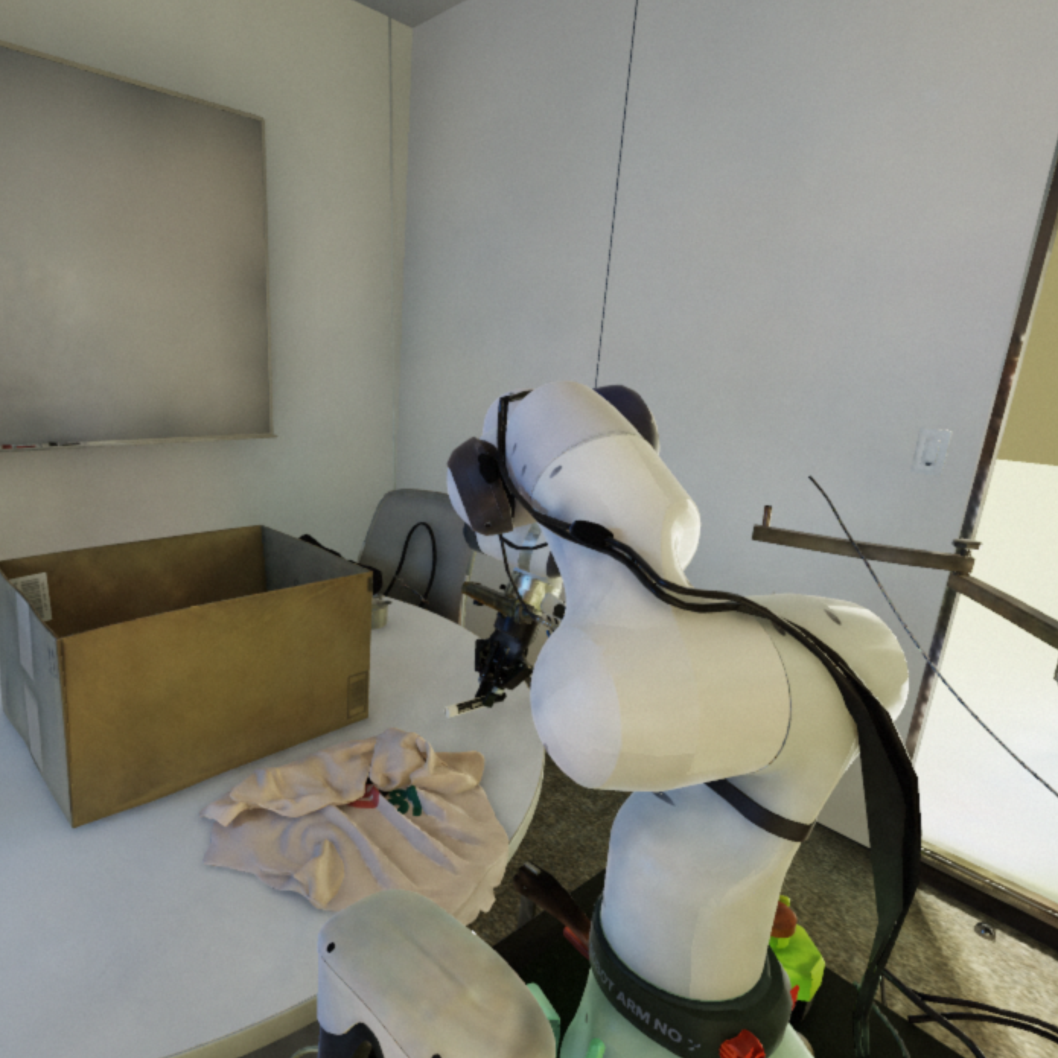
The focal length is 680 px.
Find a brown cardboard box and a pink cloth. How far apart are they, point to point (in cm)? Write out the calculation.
Brown cardboard box: pixel (130, 701), depth ≈ 87.2 cm
Pink cloth: pixel (448, 825), depth ≈ 88.6 cm
Difference in the image plane ≈ 43.9 cm
Depth difference = 88.6 - 87.2 = 1.4 cm
Distance = sqrt(difference in the image plane^2 + depth difference^2) = sqrt(43.9^2 + 1.4^2) = 43.9 cm
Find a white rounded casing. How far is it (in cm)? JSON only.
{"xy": [382, 985], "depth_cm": 39.6}
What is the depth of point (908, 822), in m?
0.41
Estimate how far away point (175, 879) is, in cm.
78.7
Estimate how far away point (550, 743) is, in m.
0.39
